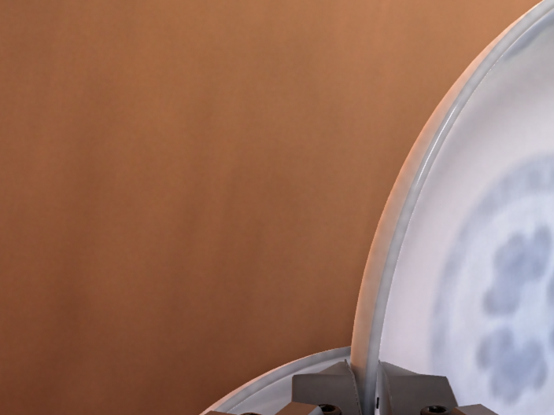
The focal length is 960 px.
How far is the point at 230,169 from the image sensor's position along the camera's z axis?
29.9cm

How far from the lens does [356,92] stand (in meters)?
0.329

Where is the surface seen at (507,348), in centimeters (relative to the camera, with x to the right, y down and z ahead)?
(6.7, 4.1, 27.9)

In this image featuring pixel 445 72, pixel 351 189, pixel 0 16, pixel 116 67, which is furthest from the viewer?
pixel 445 72

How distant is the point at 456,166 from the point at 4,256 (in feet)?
0.404

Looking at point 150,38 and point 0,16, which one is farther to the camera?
point 150,38

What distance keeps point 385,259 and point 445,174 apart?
0.056 meters

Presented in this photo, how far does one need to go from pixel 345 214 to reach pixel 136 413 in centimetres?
9.9

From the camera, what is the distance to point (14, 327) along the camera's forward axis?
0.260m

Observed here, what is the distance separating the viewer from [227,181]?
0.299 m

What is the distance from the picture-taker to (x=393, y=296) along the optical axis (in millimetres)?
244

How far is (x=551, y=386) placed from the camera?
0.962 feet

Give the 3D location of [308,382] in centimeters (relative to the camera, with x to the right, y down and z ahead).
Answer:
(0.6, 3.5, 19.0)

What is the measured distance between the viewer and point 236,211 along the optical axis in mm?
302

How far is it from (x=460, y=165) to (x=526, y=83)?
0.030 meters

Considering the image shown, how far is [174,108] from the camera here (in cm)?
28.4

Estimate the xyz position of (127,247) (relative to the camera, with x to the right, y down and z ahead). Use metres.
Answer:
(-0.044, 0.012, 0.279)

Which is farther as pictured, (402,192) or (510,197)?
(510,197)

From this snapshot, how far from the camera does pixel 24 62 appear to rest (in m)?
0.253

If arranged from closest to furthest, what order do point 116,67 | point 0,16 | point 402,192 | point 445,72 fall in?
1. point 402,192
2. point 0,16
3. point 116,67
4. point 445,72

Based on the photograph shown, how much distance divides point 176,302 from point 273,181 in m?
0.051

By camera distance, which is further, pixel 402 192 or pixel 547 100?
pixel 547 100

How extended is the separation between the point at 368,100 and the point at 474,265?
0.088m
